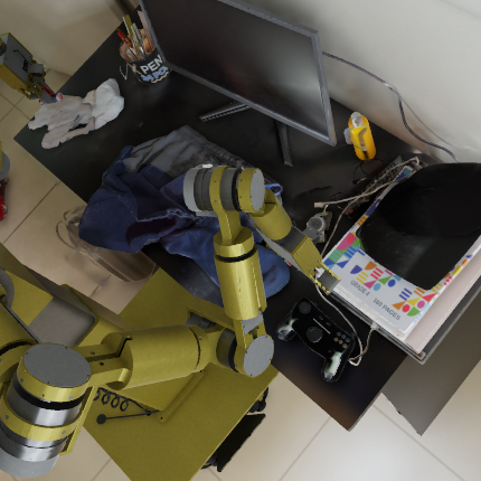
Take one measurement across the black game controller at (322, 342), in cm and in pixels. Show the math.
True size ≈ 15.1 cm
Edges: (287, 314), (346, 362)
Size in pixels = √((346 − 287)² + (362 − 314)²) = 76 px
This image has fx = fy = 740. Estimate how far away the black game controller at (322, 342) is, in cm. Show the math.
Distance = focal length × true size / size in pixels = 740 × 15.1 / 76 = 147.0 cm
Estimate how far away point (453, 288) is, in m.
1.364
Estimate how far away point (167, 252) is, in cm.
166.1
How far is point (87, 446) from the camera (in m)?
2.339
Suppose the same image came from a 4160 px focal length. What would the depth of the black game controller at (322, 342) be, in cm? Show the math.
Distance = focal length × true size / size in pixels = 4160 × 15.1 / 76 = 826.5 cm
